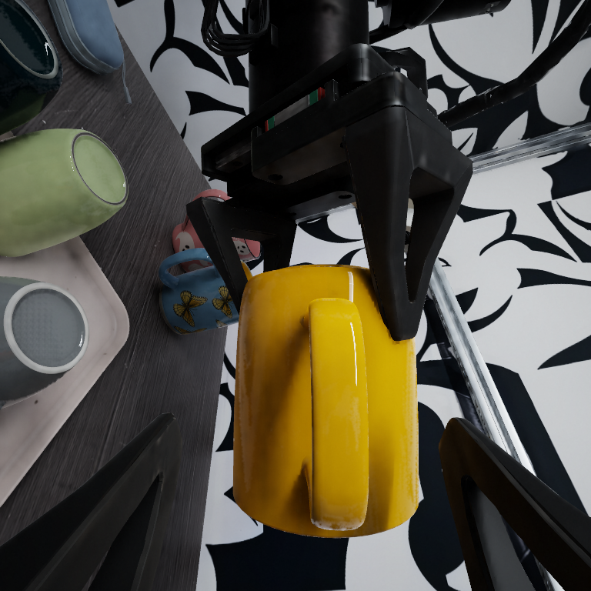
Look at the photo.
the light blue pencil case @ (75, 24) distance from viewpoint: 15.9 inches
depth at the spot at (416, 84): 7.5 inches
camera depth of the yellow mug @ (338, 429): 3.5 inches
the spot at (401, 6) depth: 6.6 inches
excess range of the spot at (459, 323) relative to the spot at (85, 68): 4.2 inches
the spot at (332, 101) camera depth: 4.8 inches
